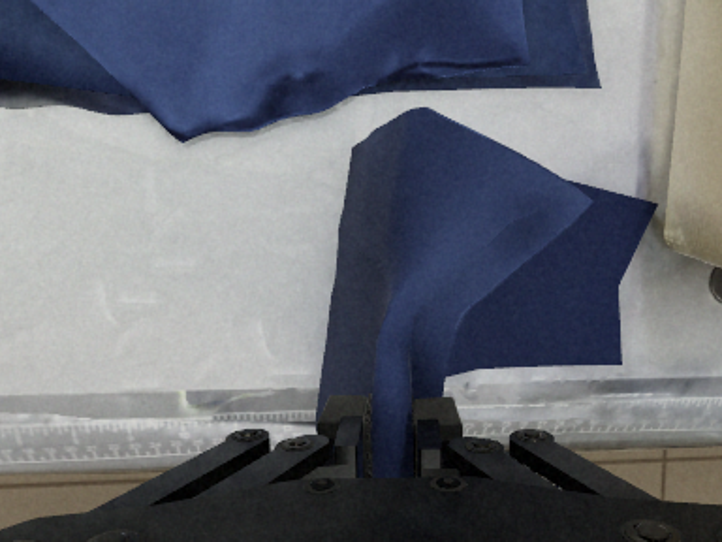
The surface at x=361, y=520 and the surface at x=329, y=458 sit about 35 mm from each other.
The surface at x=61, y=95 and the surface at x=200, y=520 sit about 273 mm from each other.
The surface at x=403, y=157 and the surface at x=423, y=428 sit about 78 mm from each other.
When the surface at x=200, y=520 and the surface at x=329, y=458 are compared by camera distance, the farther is the surface at x=329, y=458.
